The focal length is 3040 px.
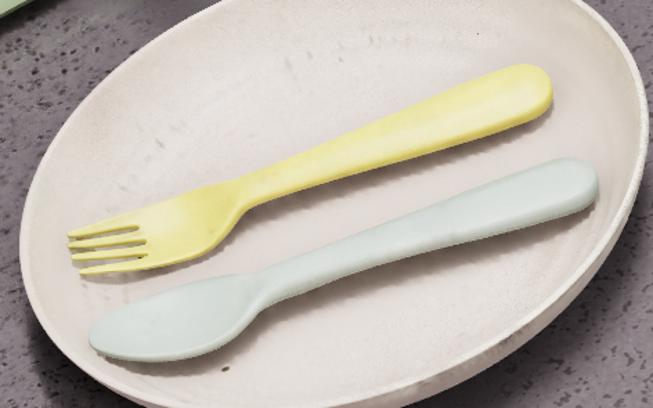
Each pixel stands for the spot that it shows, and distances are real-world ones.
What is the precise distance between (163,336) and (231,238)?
0.05 metres

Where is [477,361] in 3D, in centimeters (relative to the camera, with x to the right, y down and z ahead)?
(4.2, 4.4, 84.3)

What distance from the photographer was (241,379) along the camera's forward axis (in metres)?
0.89

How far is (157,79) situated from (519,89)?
12.2 cm

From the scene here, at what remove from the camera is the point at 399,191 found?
935 mm

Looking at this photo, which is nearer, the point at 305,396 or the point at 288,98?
the point at 305,396

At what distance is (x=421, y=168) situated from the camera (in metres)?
0.94

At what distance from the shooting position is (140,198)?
960 mm

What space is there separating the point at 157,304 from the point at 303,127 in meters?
0.09

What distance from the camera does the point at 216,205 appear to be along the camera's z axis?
941mm

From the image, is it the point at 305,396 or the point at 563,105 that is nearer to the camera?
the point at 305,396

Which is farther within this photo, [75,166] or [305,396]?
[75,166]

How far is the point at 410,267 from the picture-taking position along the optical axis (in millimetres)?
909

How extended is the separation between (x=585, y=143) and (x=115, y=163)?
152 mm

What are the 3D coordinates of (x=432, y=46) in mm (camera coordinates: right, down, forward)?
(34, -51, 974)

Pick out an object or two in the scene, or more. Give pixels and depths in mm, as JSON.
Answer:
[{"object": "yellow fork", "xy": [165, 233], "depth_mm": 943}, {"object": "spoon", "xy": [173, 329], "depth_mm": 907}]

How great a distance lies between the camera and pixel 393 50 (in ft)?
3.21

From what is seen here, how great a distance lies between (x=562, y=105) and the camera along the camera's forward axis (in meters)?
0.94
